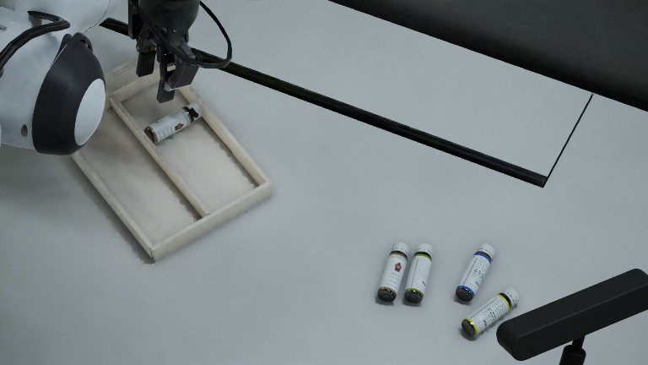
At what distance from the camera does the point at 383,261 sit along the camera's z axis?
8.498ft

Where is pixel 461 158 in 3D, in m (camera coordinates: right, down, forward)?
(0.179, -0.031, 2.689)

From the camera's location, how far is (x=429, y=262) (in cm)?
256.4

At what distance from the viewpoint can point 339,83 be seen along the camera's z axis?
9.083 feet

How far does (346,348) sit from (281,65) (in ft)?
1.514

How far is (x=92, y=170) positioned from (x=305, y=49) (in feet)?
1.150

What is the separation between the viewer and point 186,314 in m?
2.550

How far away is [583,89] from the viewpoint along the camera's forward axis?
2749mm

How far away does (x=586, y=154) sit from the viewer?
8.806 feet

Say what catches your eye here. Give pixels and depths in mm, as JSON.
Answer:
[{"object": "white vial", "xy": [162, 131], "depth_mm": 2699}]

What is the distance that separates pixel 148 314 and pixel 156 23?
35.9 cm

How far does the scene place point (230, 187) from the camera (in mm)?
2667

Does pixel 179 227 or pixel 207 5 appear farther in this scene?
pixel 207 5

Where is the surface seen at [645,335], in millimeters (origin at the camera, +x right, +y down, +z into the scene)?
(391, 186, 2512)

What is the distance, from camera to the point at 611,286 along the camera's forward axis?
2.109 meters

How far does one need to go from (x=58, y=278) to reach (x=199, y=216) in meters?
0.196

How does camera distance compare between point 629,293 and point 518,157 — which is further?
point 518,157

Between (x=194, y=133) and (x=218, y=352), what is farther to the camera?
(x=194, y=133)
